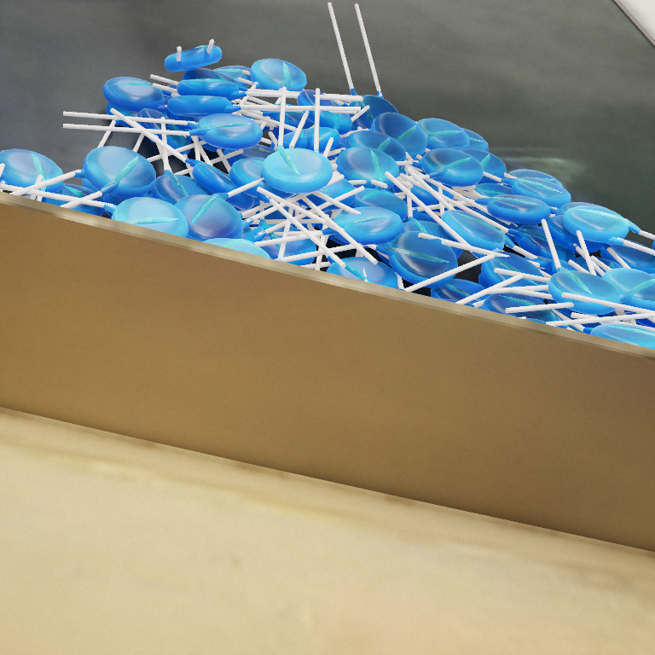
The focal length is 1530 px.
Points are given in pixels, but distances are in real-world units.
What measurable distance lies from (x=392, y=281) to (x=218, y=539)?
0.096 metres

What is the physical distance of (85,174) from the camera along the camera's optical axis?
0.279 metres

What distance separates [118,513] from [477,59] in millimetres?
293

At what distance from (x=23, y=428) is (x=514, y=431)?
0.223ft

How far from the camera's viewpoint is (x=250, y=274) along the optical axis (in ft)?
0.672

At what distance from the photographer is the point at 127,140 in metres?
0.332

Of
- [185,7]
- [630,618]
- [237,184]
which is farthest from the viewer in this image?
[185,7]

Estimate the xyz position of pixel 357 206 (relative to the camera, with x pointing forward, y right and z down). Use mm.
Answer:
(306, 6, -24)

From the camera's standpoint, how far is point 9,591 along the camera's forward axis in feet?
0.587

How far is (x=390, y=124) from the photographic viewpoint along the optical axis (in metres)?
0.347

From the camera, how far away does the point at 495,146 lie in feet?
1.272

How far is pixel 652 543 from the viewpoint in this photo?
218 mm

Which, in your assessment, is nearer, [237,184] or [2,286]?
[2,286]

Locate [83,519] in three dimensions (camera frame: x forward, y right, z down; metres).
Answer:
(0.195, -0.031, 0.025)

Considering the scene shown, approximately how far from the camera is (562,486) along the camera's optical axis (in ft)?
0.706

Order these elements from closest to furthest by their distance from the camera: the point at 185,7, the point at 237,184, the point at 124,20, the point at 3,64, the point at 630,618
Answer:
the point at 630,618 → the point at 237,184 → the point at 3,64 → the point at 124,20 → the point at 185,7

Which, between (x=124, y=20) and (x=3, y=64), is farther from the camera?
(x=124, y=20)

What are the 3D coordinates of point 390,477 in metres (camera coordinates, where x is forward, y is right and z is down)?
(0.215, 0.009, 0.021)

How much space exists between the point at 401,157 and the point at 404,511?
13.2 cm

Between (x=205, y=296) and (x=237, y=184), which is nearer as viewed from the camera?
(x=205, y=296)

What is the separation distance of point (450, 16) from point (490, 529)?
0.317 meters

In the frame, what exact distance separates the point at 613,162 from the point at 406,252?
0.131 metres

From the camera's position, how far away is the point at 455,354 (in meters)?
0.208
